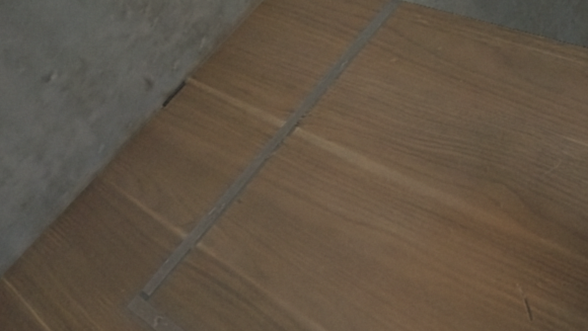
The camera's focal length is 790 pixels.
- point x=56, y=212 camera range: 104.0 cm.
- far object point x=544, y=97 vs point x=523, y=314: Point x=544, y=97.
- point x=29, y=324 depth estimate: 94.3 cm.
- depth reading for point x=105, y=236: 97.5 cm.
